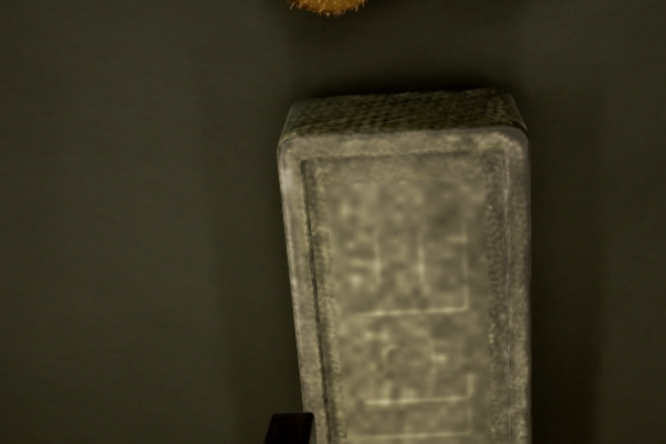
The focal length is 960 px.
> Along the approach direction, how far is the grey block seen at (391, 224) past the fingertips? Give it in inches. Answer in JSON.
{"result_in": 1.4}
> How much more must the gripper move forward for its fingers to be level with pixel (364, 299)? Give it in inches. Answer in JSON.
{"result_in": 1.6}
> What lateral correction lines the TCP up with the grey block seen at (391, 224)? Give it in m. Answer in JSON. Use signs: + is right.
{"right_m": -0.030}
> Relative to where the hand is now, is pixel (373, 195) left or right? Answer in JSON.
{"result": "left"}
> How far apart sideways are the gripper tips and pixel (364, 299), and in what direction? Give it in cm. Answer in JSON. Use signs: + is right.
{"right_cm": -3.5}
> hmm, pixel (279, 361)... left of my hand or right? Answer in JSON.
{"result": "left"}
